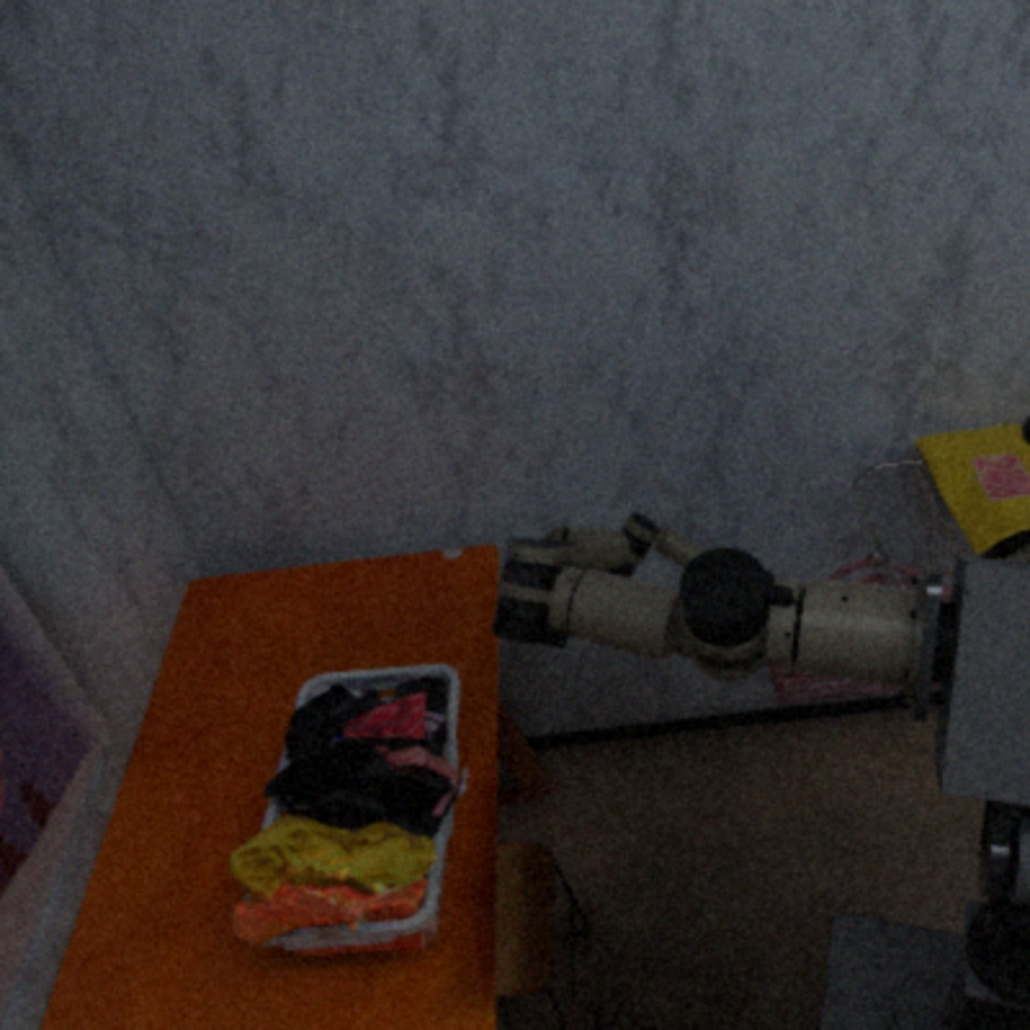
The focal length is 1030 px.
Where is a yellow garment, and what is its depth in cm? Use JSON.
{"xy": [400, 856], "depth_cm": 130.4}
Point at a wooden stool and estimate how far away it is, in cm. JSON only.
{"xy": [529, 861], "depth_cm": 184.1}
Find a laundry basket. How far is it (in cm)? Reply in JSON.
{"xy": [333, 933], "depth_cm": 127.2}
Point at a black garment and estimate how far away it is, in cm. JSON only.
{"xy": [338, 791], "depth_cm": 137.9}
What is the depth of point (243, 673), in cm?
181.2
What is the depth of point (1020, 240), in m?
1.778
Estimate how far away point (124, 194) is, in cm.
159.4
